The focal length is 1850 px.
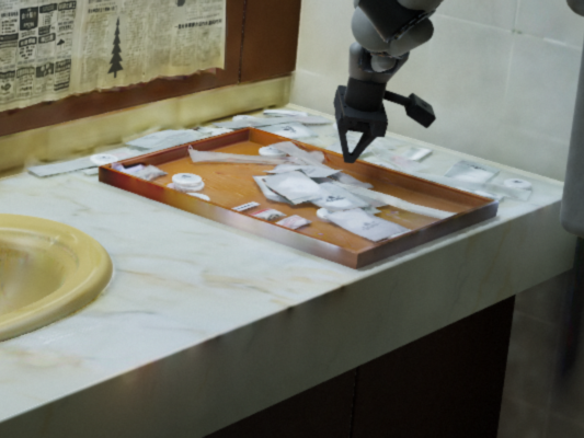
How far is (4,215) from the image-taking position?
246.8cm

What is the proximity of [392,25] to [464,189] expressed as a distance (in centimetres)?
56.9

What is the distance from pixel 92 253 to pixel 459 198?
0.629m

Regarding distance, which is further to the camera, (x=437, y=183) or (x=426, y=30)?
(x=437, y=183)

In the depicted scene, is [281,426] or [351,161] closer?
[281,426]

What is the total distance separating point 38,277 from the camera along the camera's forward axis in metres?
2.407

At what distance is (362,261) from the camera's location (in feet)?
8.062

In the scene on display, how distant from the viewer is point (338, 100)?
2.757 meters

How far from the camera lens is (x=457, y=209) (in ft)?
8.937

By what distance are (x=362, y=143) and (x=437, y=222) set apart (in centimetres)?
22.7

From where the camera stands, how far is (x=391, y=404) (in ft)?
9.090

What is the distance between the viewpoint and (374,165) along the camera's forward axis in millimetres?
2829

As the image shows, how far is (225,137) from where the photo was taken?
2.918 m

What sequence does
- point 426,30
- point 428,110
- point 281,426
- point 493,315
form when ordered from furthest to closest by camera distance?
1. point 493,315
2. point 428,110
3. point 281,426
4. point 426,30

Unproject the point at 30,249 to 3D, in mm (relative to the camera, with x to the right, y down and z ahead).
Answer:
(-343, 39, 2421)

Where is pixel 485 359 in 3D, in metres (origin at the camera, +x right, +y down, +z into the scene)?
(0.312, 0.227, 2.973)

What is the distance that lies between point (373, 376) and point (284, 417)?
21.0 centimetres
